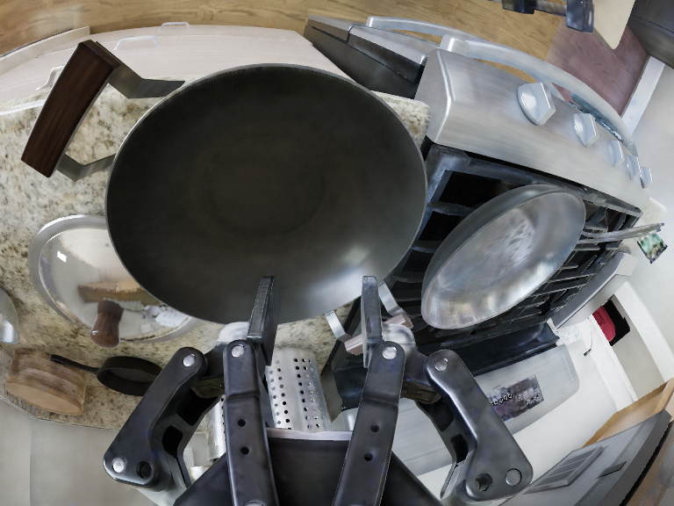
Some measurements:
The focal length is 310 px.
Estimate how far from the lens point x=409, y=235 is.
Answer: 285 millimetres
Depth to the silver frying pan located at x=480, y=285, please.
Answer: 448 millimetres
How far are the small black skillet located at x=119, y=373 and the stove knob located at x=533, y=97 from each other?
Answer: 811 millimetres
